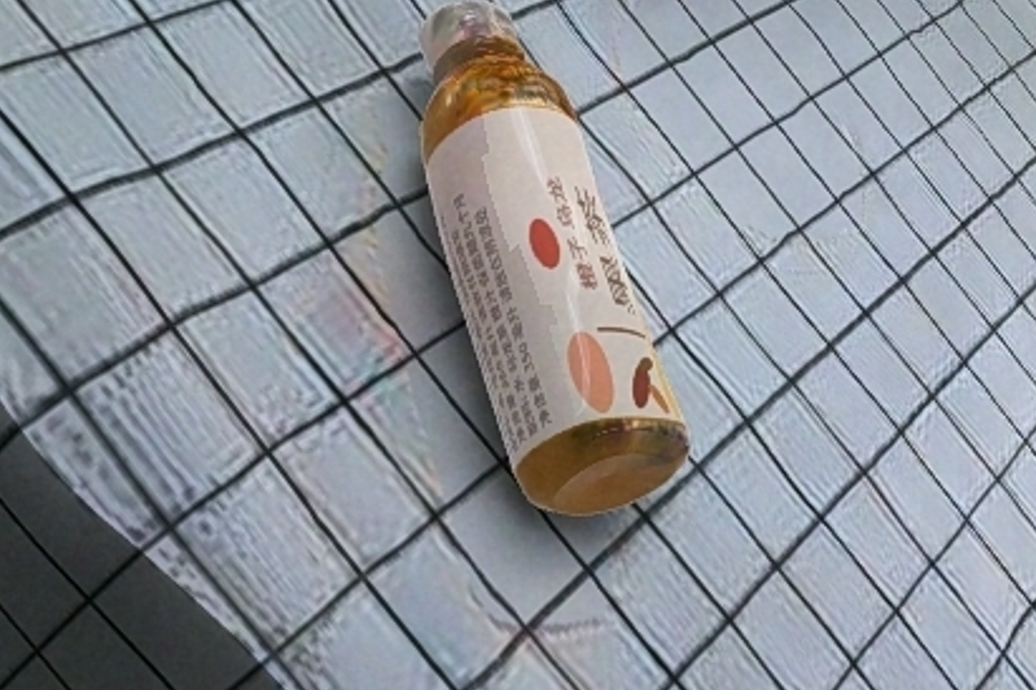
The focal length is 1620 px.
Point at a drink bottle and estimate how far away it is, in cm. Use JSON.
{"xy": [591, 414], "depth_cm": 51.1}
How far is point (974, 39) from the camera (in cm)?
91.2
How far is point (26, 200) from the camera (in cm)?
47.7
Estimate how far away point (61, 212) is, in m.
0.482
